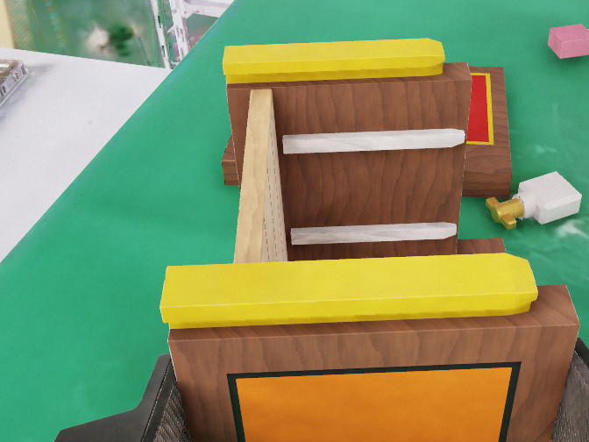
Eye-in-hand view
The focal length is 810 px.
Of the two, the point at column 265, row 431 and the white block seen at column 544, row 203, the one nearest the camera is the point at column 265, row 431.
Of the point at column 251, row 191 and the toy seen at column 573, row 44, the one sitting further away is the toy seen at column 573, row 44.
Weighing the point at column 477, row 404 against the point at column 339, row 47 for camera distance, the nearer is the point at column 477, row 404.
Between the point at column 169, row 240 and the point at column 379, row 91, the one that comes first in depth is the point at column 379, row 91.
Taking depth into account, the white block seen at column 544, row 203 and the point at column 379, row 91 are 0.123 m apart.
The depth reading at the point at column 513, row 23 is 0.465 m.
